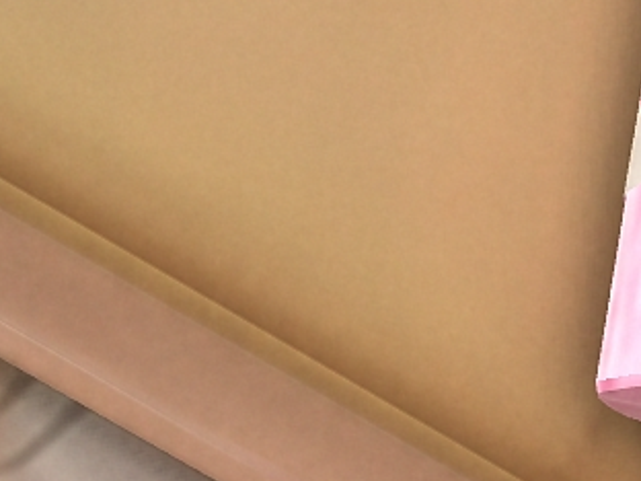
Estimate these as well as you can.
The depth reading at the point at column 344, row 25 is 157 mm.
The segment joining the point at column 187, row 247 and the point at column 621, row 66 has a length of 53 mm.
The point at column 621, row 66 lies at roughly 160 mm from the camera.
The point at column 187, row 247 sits 150 mm from the camera.
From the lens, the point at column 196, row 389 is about 217 mm away.
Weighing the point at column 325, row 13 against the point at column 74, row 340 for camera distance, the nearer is the point at column 325, row 13.
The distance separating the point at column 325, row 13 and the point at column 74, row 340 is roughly 106 mm.
